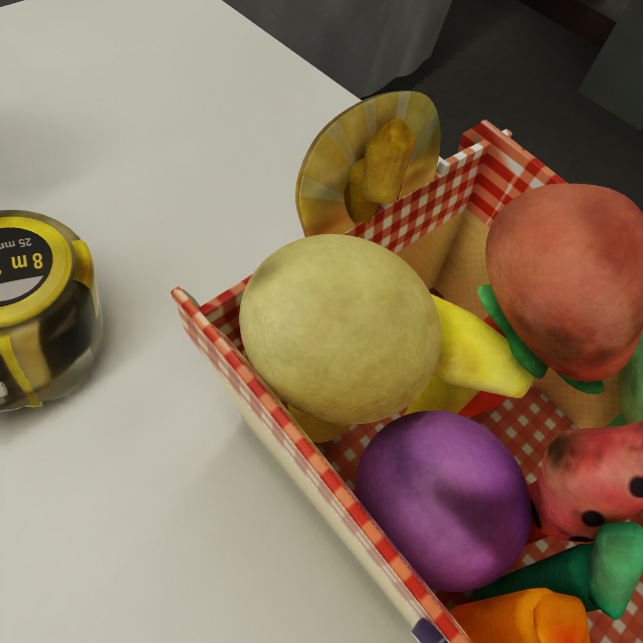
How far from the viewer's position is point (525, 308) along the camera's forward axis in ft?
0.598

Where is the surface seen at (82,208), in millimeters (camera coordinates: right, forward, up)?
(-137, 328, 65)

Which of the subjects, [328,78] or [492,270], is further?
[328,78]

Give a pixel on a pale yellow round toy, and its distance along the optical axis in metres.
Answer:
(372, 362), 0.161 metres

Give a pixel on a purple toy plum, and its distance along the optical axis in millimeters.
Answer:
(470,543), 166 millimeters

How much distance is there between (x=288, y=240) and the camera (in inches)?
13.50

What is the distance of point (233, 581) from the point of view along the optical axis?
0.775 feet

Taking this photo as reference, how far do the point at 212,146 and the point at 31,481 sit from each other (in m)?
0.232

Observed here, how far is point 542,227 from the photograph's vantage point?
0.180 metres

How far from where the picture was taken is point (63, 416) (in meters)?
0.261

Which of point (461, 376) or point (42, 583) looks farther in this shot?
point (42, 583)

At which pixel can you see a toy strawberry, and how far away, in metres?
(561, 259), 0.172 metres

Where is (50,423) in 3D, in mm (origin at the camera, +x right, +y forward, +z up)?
(-122, 258, -46)

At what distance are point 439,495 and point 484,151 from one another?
165 mm

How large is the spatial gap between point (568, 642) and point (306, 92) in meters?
0.382

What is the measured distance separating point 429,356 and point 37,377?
17.1 cm

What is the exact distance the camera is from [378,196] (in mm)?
206

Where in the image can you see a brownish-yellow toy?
(387, 171)

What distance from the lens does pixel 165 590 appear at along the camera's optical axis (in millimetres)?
230

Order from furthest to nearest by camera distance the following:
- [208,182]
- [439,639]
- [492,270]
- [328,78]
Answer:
1. [328,78]
2. [208,182]
3. [492,270]
4. [439,639]

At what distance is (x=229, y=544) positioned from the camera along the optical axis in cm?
24.4
